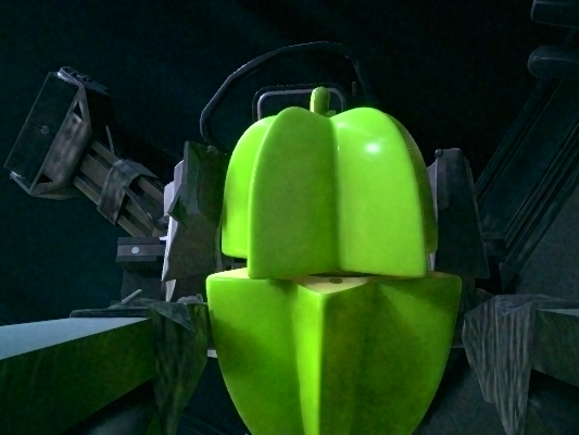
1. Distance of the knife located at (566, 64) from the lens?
28.0 cm
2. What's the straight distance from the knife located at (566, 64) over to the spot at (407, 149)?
24.0 cm
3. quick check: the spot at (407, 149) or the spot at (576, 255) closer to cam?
The spot at (407, 149)
